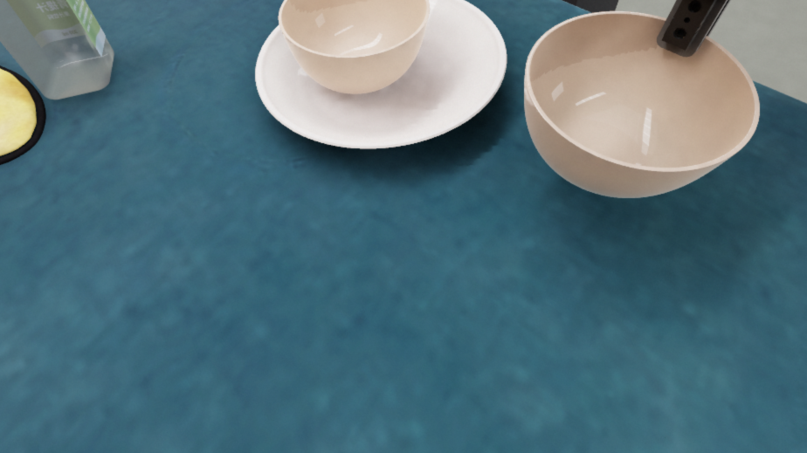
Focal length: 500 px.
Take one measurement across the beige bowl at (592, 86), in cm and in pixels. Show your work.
Physical size ≈ 11.8 cm
Edge pixels: (524, 104), (759, 104)
Size in the image = 759 − 524 = 235 px
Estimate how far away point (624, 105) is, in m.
0.326
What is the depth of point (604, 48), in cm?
31.4
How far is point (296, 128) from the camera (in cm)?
36.1
